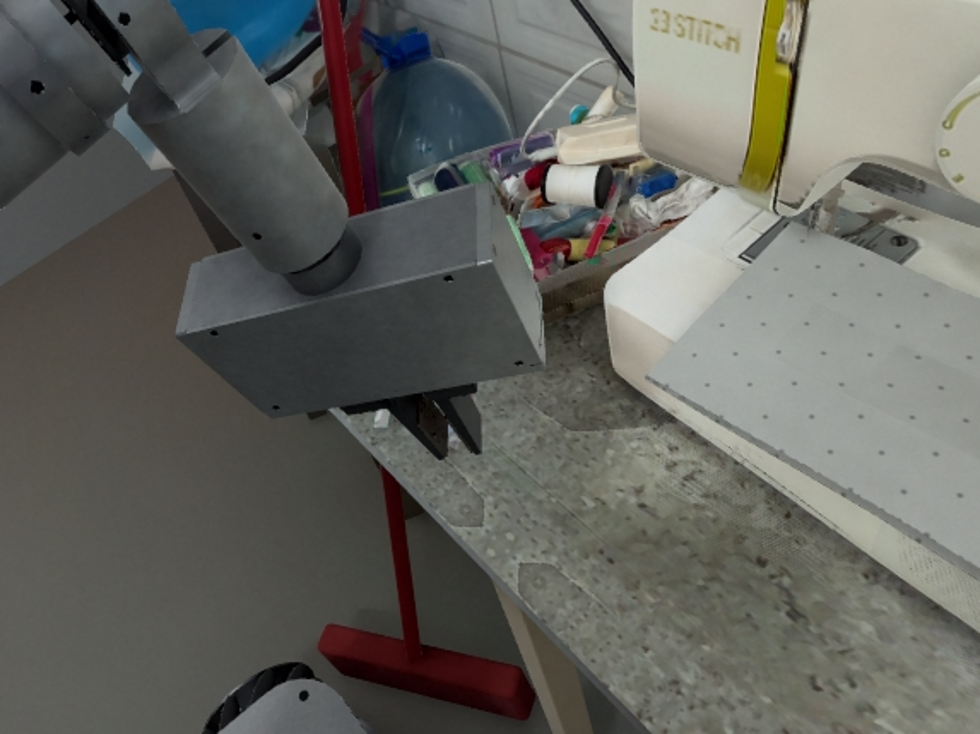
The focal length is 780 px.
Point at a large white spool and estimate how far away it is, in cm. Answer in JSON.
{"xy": [575, 185], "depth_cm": 53.5}
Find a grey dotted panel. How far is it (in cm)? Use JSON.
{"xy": [826, 312], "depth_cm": 39.0}
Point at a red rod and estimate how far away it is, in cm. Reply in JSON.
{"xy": [401, 661], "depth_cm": 109.1}
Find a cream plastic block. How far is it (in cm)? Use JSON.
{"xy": [592, 137], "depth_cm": 53.9}
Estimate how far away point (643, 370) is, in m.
0.468
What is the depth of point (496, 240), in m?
0.309
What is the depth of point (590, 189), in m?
0.528
